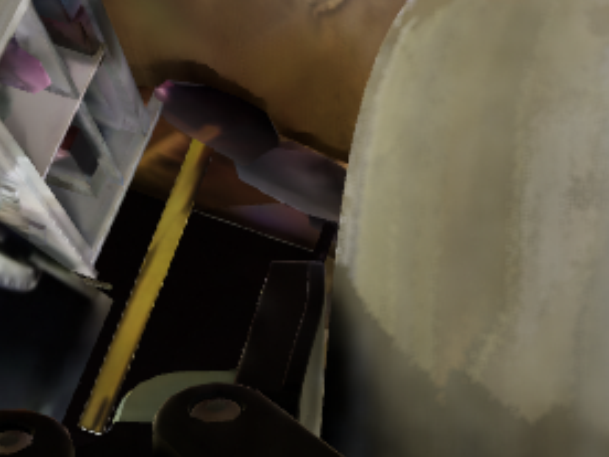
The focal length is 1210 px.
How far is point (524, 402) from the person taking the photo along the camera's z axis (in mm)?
117

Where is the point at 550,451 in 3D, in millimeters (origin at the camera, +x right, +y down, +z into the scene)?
(24, 21, 116)

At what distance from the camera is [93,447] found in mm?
119

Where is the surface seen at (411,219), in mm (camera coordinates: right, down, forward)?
(11, -1, 129)

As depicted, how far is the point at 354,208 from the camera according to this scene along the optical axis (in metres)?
0.14

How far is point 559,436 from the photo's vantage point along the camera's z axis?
0.12 meters

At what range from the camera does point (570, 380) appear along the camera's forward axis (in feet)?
0.38

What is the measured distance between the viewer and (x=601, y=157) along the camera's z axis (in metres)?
0.12

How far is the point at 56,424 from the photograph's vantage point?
11.3cm

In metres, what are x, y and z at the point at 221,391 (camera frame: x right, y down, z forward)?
(-0.008, 0.015, 0.116)

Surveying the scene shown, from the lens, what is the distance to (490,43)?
0.12 m

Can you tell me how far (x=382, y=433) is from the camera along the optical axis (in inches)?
5.13
